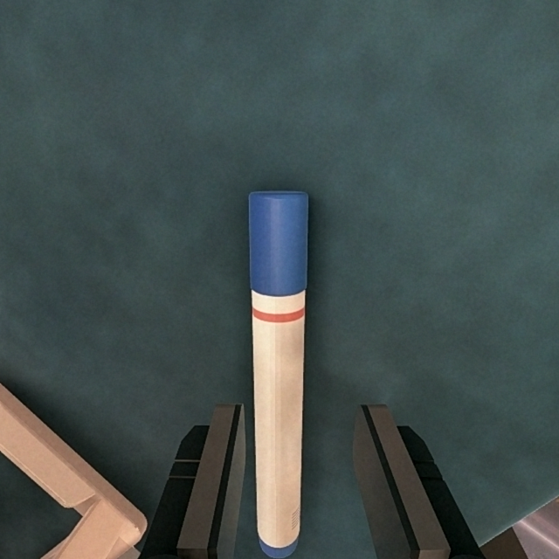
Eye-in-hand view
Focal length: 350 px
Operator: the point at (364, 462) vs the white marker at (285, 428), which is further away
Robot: white marker at (285, 428)
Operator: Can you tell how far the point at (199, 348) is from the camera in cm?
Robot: 14.2
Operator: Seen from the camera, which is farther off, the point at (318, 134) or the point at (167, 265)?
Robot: point at (167, 265)
